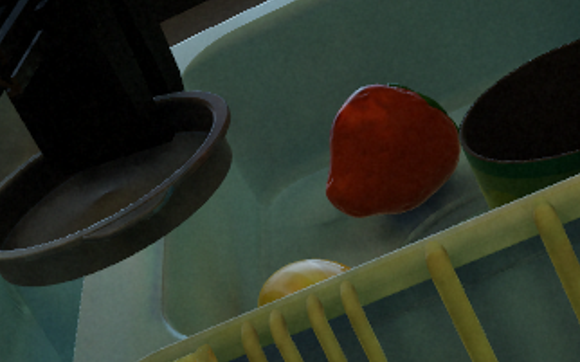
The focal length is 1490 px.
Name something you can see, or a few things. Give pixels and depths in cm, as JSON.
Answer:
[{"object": "red strawberry", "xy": [406, 157], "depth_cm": 47.1}]

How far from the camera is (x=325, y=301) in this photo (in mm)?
329

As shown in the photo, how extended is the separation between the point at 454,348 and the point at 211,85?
222 mm

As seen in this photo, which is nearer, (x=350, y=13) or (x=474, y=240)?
(x=474, y=240)

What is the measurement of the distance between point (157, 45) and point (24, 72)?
0.199 feet

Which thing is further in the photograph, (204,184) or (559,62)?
(559,62)

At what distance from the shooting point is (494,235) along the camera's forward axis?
0.324 meters

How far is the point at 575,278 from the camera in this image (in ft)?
1.054

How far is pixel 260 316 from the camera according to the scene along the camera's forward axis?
13.10 inches

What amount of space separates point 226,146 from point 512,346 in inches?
3.12

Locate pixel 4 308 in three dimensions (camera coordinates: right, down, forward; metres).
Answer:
(-0.084, 0.038, 0.433)

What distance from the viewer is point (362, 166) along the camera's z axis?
1.556ft

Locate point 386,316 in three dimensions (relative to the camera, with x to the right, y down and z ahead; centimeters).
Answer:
(2.2, 3.0, 33.7)

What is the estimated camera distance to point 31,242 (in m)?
0.329

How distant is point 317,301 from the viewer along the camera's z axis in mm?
328

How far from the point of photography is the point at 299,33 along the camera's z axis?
540 millimetres

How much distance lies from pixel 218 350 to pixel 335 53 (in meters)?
0.229
